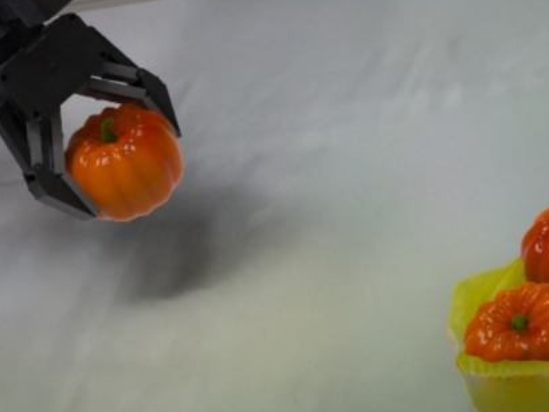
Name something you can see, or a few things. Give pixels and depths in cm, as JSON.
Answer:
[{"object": "orange pumpkin", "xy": [124, 172], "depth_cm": 149.0}]

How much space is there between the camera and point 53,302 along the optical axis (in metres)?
1.626

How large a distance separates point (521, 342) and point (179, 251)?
0.385 m

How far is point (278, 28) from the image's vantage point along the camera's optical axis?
5.896 ft

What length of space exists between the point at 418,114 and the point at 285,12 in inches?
8.95

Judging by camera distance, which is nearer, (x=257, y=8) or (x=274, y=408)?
(x=274, y=408)

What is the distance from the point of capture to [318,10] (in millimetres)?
1796

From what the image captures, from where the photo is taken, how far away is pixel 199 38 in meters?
1.833

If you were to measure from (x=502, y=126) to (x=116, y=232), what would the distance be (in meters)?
0.315

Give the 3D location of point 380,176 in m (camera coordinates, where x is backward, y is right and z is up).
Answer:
(-1.591, 0.079, 0.022)

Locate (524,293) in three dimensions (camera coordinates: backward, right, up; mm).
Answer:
(-1338, 157, -55)

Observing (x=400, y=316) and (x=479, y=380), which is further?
(x=400, y=316)

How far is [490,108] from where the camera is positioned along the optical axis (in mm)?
1604

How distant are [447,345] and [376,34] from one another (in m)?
0.391

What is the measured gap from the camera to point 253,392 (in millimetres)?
1463

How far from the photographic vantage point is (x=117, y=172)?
1.491 meters

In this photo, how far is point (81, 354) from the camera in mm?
1565

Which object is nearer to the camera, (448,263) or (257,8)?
(448,263)
